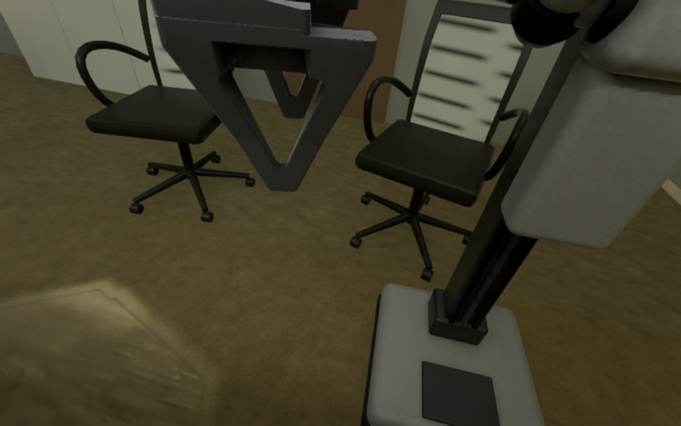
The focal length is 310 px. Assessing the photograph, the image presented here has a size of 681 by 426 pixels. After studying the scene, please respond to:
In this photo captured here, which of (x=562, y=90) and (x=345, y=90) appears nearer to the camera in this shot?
(x=345, y=90)

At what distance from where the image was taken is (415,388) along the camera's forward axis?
0.844m

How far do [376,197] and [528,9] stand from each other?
132.2 centimetres

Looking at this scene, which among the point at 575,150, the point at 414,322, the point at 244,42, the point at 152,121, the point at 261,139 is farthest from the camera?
the point at 152,121

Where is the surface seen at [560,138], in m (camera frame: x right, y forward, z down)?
(0.316, 0.439, -0.106)

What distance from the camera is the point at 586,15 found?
35.5cm

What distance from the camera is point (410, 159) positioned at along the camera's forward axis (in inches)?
47.41

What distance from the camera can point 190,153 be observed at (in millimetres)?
1618

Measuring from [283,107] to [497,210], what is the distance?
24.39 inches

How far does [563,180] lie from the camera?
1.522ft

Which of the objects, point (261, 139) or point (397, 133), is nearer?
point (261, 139)

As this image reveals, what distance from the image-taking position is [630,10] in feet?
1.067

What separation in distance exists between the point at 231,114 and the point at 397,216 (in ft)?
4.738

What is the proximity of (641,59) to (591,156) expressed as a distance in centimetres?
13.5

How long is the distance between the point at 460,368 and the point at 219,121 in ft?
4.471

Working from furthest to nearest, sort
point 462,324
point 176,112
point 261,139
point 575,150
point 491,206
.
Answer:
point 176,112 > point 462,324 > point 491,206 > point 575,150 > point 261,139

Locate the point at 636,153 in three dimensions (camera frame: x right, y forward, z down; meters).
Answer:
(0.407, 0.420, -0.082)

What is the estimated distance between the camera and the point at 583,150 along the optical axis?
1.416ft

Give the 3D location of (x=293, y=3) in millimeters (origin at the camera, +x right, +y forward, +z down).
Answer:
(-15, 97, -66)

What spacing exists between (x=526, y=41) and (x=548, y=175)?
197 mm

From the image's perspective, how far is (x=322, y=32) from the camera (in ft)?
0.325

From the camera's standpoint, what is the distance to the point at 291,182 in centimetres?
14.7

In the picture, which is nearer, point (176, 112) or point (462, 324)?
point (462, 324)
